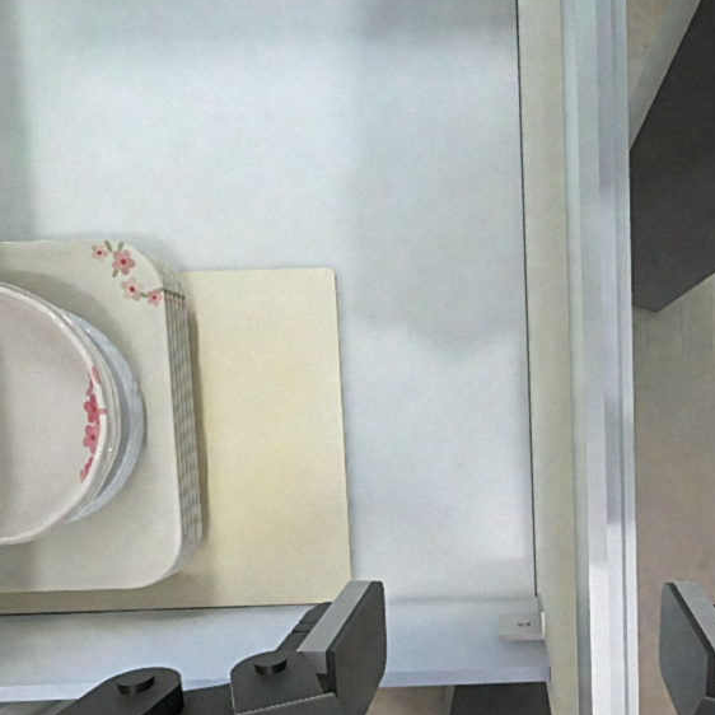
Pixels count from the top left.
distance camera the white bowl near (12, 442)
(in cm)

51.7

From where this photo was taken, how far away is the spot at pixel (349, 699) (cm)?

11.6

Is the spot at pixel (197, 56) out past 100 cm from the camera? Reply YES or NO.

NO

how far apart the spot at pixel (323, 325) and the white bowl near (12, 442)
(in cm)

22.3

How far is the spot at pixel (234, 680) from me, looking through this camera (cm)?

10.2

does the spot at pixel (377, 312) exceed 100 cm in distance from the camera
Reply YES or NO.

NO

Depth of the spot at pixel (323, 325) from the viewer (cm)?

54.7

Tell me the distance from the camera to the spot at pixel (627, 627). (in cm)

18.9

